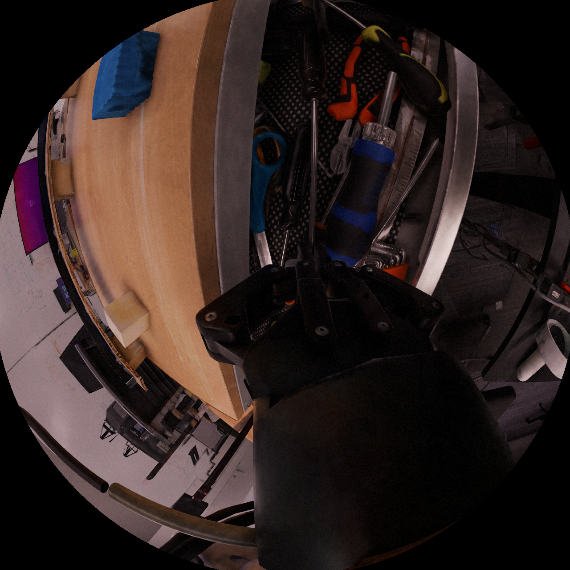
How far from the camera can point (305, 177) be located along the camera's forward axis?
16.0 cm

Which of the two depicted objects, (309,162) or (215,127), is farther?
(309,162)

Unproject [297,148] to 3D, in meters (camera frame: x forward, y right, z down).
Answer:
(0.144, 0.010, -0.116)

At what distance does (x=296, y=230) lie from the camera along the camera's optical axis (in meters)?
0.207

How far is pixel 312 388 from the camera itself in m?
0.038

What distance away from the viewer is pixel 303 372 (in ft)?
0.204

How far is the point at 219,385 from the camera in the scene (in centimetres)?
20.7

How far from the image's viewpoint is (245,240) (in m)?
0.156

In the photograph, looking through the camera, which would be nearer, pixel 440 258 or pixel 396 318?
pixel 396 318

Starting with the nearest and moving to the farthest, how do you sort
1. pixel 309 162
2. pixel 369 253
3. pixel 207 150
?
1. pixel 207 150
2. pixel 309 162
3. pixel 369 253

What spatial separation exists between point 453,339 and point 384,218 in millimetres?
1252

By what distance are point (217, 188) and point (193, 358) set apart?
176 mm

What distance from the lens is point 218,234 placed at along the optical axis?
0.124 metres

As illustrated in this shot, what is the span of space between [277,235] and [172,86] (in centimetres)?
17.8

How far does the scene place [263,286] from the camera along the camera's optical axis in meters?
0.102

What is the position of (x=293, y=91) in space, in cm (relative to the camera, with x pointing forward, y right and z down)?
(13.1, 0.8, -18.7)

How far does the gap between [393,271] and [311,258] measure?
0.293 feet
